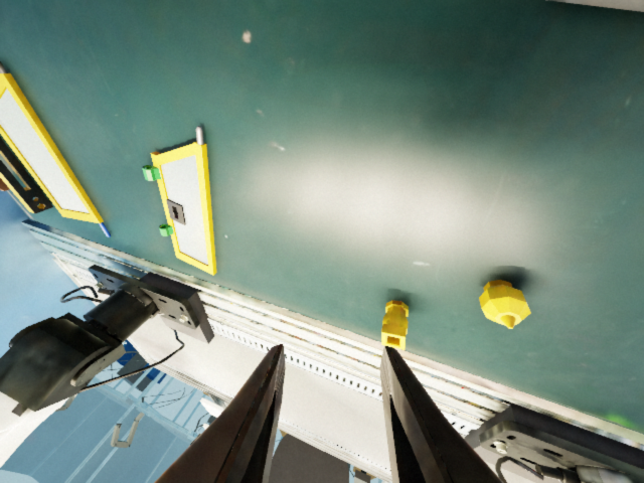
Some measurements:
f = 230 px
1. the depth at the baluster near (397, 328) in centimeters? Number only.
19.1
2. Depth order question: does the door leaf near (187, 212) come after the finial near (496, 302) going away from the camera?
Yes.
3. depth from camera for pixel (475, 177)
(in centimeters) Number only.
13.5
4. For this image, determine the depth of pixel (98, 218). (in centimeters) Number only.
31.4
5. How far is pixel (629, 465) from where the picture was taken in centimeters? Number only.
21.1
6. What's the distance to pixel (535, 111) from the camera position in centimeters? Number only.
11.0
